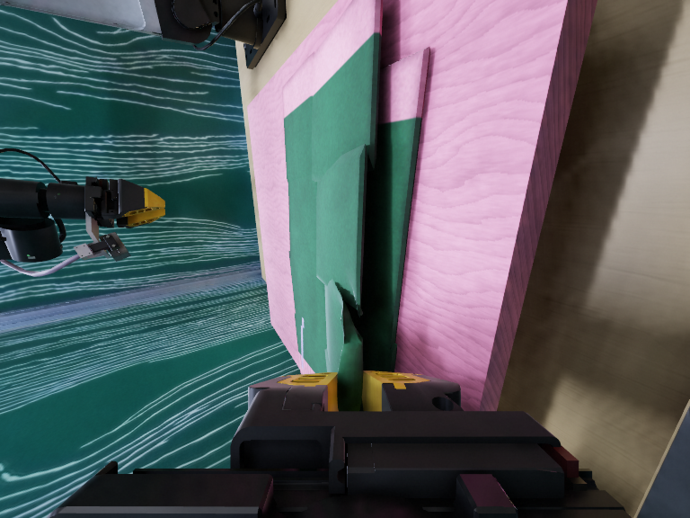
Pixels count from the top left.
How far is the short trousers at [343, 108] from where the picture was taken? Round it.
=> 13 cm
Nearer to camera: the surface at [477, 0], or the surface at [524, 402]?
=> The surface at [477, 0]
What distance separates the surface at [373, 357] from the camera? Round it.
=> 16 cm
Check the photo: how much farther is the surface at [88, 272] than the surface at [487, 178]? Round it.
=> 50 cm
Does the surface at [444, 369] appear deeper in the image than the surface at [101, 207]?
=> No
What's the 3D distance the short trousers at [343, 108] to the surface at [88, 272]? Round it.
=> 78 cm
